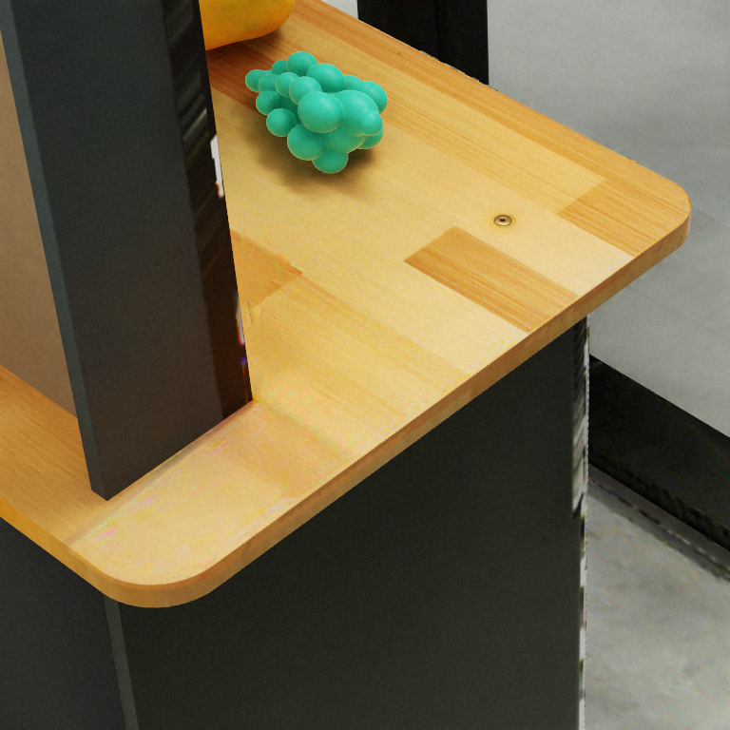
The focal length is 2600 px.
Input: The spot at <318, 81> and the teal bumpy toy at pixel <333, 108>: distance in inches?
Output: 0.9
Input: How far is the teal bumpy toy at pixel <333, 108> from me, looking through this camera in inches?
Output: 40.2
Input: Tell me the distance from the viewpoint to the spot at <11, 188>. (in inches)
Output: 35.0
